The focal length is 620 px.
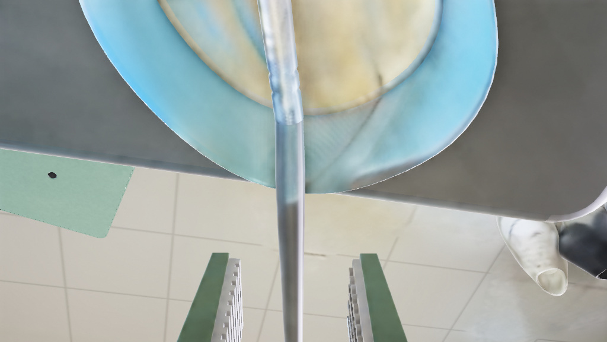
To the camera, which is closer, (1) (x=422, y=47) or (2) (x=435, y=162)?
(1) (x=422, y=47)

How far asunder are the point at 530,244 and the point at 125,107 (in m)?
1.30

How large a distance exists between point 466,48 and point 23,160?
77.3 cm

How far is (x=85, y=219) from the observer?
0.89 m

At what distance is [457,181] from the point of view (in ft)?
0.73

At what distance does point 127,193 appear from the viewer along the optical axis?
1.32 meters

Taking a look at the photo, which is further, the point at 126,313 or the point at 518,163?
the point at 126,313

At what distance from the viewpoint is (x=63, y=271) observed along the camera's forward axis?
149.9 centimetres

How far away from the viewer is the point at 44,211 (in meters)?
0.88

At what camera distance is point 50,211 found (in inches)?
34.67

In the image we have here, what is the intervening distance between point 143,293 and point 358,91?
1.48 meters

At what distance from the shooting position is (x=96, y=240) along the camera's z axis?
1.42m

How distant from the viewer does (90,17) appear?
0.14 meters

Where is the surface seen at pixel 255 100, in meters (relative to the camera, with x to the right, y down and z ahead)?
(-0.014, -0.021, 0.182)

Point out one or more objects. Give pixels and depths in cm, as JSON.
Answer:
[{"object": "paintbrush", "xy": [293, 275], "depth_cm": 18.4}]

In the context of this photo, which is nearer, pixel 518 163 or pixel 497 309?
pixel 518 163

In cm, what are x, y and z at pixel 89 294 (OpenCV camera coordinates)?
(-53.7, 31.0, 156.3)

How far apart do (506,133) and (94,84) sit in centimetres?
13.4
